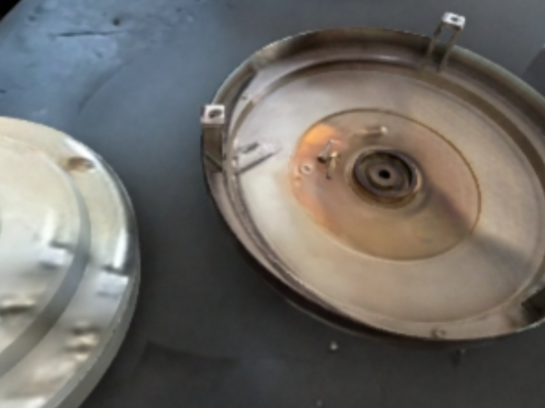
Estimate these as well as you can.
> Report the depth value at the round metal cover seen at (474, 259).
Roughly 217 mm.
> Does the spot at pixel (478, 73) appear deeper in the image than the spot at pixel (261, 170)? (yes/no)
Yes.
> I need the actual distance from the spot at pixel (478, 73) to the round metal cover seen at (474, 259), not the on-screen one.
Roughly 133 mm.
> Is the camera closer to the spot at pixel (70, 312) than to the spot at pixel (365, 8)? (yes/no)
Yes.
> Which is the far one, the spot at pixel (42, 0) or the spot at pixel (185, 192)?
The spot at pixel (42, 0).
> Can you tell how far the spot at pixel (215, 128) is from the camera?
Roughly 195 mm.
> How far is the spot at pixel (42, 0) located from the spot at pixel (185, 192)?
Roughly 208 mm.
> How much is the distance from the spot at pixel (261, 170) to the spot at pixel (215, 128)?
Roughly 51 mm.
